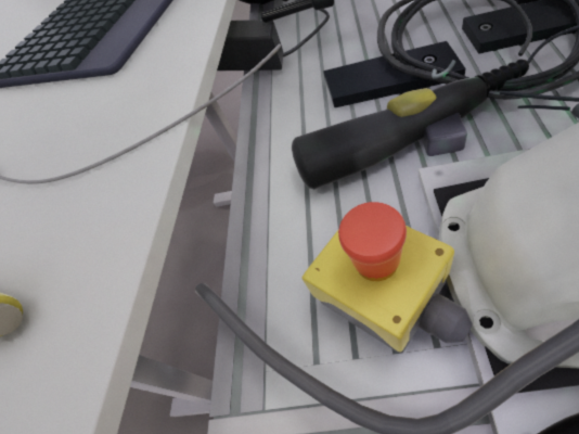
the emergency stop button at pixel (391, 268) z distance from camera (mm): 191
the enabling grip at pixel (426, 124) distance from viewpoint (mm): 320
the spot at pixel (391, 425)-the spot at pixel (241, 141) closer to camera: spot at pixel (391, 425)
